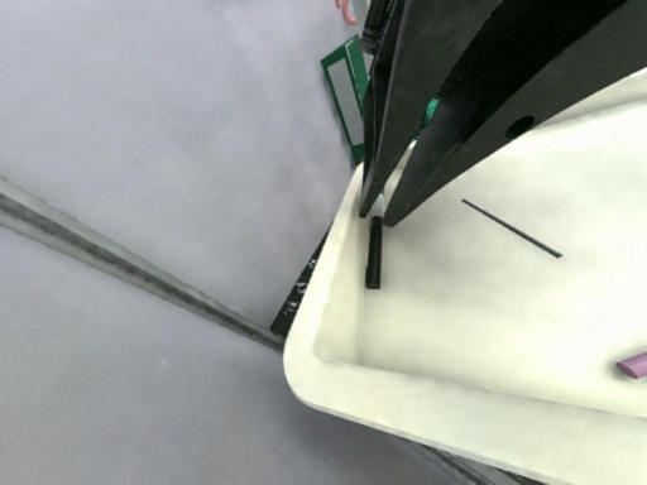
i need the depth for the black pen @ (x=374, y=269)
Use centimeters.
11.9cm or so.

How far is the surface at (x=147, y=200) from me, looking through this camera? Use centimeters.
I'd say 24.1cm.

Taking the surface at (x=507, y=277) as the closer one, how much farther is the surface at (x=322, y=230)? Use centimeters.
Approximately 44.7cm.

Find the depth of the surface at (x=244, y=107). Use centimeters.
The surface at (x=244, y=107) sits about 32.8cm away.

